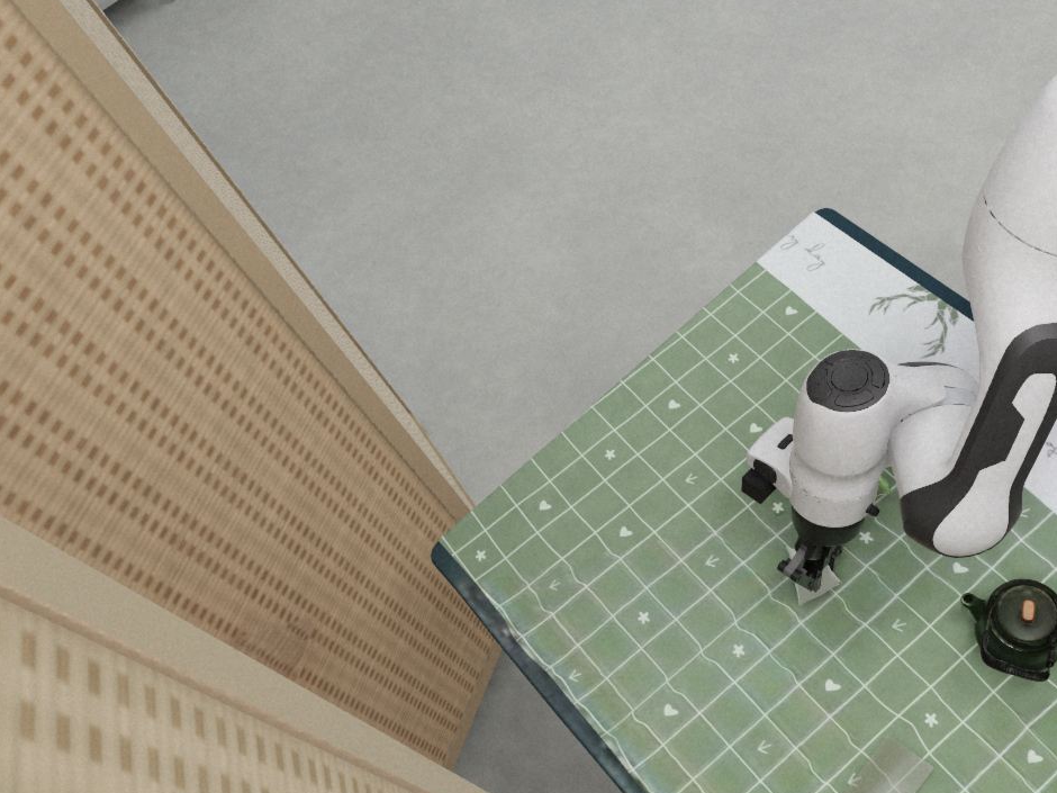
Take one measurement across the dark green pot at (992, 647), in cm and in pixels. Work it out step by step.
True size ≈ 10.9 cm
Edge pixels: (1004, 582), (1041, 681)
Size in pixels = sqrt((1041 - 1004)^2 + (681 - 582)^2) = 106 px
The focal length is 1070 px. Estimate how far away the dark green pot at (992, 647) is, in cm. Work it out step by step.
Depth = focal length * true size / size in pixels = 1070 * 10.9 / 106 = 110.0 cm
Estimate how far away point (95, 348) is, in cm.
96.3
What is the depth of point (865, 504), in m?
1.021
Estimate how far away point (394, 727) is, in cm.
164.0
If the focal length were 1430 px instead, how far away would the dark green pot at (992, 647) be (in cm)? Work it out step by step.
Depth = focal length * true size / size in pixels = 1430 * 10.9 / 106 = 147.0 cm
